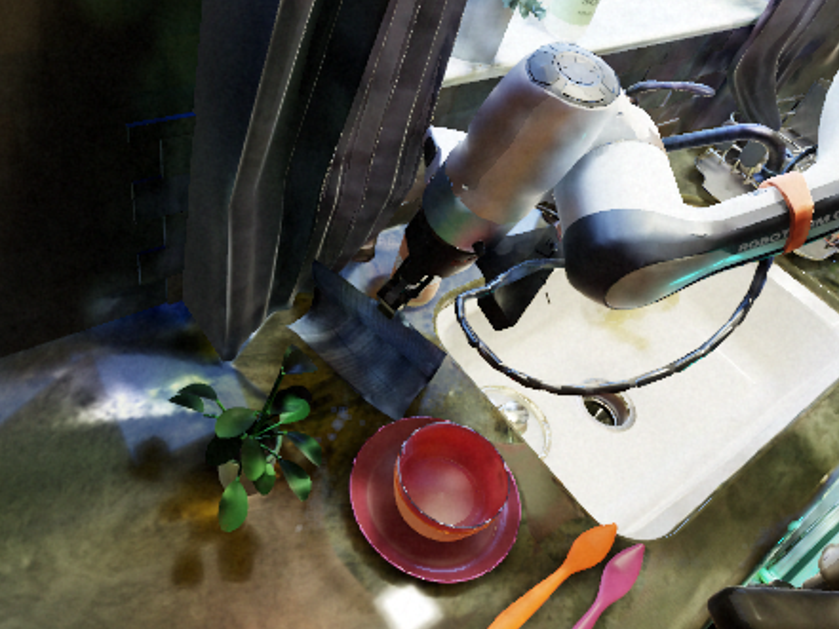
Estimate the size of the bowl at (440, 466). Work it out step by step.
Actual size ≈ 11.8 cm
Opposite edges: (398, 476), (509, 476)
Size in pixels = 509 - 398 = 111 px
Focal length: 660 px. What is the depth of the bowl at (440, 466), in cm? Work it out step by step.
Depth = focal length · actual size / size in pixels = 660 · 11.8 / 111 = 70.2 cm
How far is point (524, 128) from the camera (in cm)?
48.6
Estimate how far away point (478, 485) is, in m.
0.727
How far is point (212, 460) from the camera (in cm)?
61.4
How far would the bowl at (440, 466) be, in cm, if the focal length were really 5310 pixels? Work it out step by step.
Depth = focal length · actual size / size in pixels = 5310 · 11.8 / 111 = 564.5 cm
